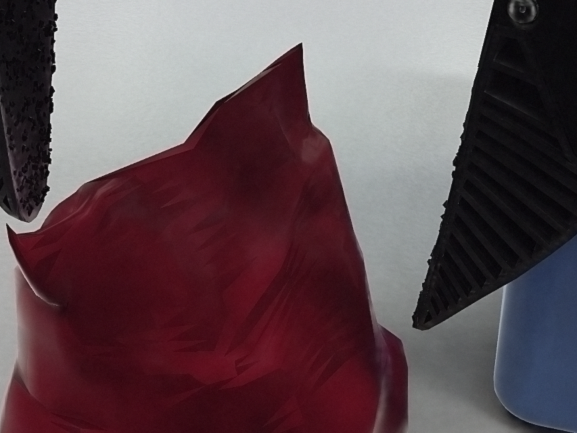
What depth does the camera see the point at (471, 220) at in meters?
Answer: 0.259
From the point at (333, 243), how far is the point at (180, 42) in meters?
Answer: 0.297
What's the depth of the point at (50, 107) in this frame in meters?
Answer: 0.299
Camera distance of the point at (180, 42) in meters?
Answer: 0.581
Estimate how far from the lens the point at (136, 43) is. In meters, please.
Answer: 0.574
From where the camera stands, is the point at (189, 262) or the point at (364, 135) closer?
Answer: point at (189, 262)
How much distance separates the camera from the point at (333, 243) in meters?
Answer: 0.299
